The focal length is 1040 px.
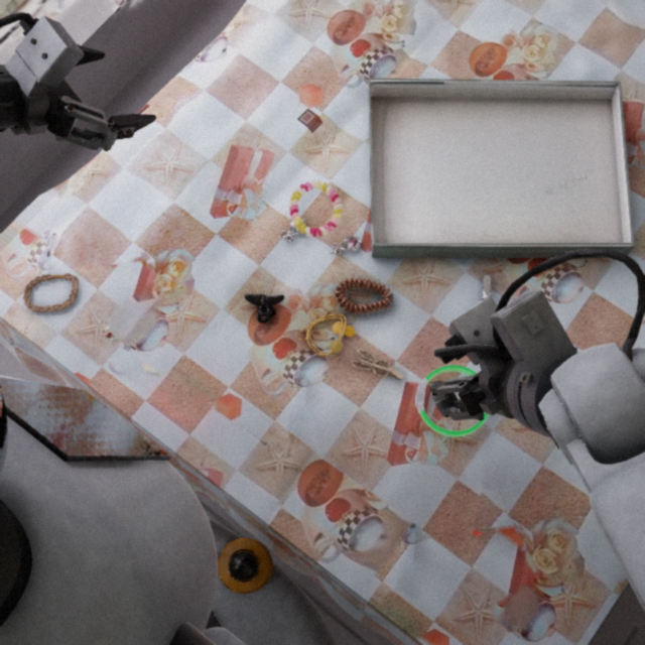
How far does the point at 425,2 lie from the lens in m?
1.33

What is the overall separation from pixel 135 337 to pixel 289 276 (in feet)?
0.62

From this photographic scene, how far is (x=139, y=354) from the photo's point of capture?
46.23 inches

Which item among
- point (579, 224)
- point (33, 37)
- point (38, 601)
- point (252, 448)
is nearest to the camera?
point (38, 601)

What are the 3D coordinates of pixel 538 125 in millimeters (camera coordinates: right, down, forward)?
(262, -239, 1262)

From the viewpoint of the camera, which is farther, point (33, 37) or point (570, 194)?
point (570, 194)

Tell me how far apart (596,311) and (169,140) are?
1.775 ft

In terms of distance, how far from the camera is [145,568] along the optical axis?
1.691 ft

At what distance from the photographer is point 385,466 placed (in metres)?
1.12

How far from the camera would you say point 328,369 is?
1.16 m

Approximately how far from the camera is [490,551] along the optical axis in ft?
3.57

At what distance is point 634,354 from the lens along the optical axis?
785mm

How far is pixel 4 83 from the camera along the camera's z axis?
96.6 cm

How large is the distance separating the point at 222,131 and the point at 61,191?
20.5 centimetres

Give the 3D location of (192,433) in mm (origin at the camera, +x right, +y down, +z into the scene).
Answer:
(-142, 122, 1139)

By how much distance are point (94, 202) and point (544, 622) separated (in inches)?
27.27

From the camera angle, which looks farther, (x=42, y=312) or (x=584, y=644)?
(x=42, y=312)
